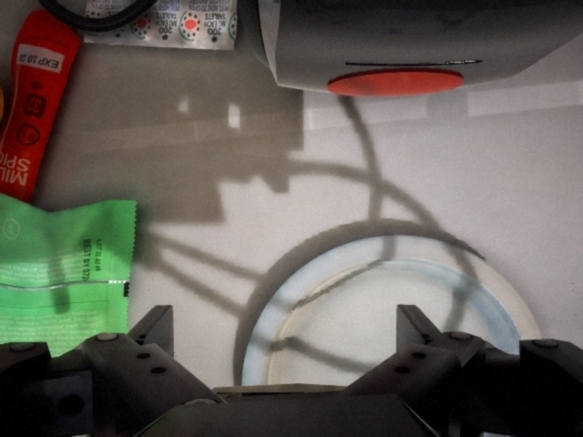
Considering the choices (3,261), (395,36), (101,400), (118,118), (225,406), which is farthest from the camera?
(118,118)

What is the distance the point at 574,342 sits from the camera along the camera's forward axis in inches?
11.37

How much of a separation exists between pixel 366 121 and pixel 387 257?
69mm

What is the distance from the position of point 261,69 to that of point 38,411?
196 mm

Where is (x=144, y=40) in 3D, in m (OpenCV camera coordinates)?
(-0.072, -0.087, 0.273)

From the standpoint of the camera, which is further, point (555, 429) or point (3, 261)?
point (3, 261)

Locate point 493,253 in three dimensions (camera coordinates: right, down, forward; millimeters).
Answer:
(103, 18, 285)

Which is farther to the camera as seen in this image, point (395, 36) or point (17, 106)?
point (17, 106)

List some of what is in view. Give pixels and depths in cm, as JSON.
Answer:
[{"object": "black power cord", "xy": [117, 21], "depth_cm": 26.0}]

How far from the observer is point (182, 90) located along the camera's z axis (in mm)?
279

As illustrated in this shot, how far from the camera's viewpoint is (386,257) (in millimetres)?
268

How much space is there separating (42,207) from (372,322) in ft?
0.585

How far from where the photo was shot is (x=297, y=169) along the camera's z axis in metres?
0.282

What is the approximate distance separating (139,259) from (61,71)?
9.9 cm

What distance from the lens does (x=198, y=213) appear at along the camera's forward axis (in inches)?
11.16

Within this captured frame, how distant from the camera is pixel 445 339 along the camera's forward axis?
13.6 cm

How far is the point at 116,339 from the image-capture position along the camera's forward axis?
0.137 metres

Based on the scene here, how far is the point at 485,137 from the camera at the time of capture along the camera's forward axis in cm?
28.1
